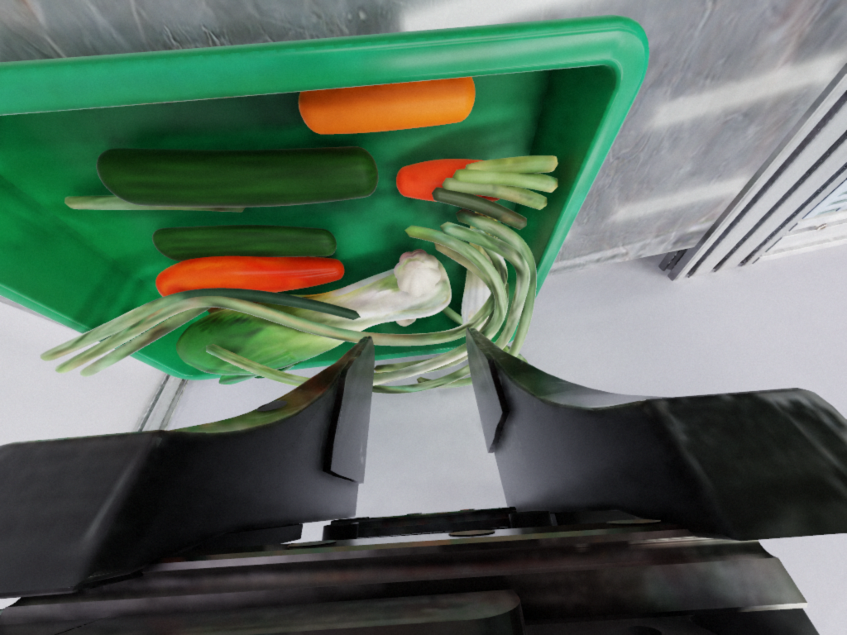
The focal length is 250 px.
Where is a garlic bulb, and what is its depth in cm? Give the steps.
Pixel: (417, 264)
Edge pixels: (411, 252), (423, 293)
Size in the image = sqrt((423 - 411)**2 + (293 - 252)**2) = 43 px
True size ~ 3.4 cm
Distance = focal length * true size / size in the image = 250 * 3.4 / 43 = 19.8 cm
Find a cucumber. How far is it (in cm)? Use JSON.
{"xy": [331, 167], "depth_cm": 15.1}
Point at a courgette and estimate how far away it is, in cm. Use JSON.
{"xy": [165, 243], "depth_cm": 18.8}
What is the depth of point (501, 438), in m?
0.098
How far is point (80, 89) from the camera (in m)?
0.092
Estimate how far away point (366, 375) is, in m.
0.125
